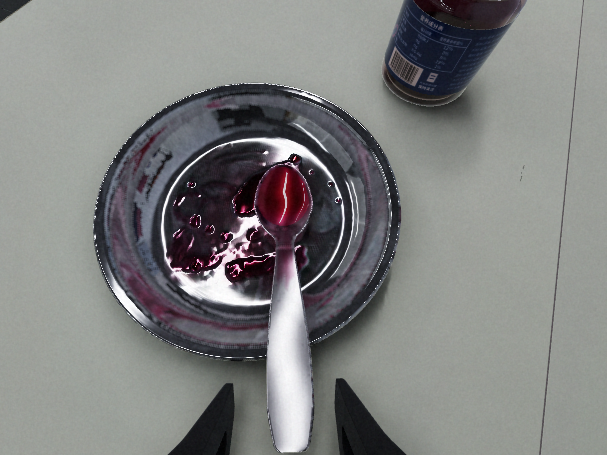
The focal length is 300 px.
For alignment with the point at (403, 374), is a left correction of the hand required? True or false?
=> false
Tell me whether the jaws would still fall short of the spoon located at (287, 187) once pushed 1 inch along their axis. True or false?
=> true
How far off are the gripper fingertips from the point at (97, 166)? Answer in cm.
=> 15.8
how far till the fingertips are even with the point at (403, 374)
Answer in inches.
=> 0.6
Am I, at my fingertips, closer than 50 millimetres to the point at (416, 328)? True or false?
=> false
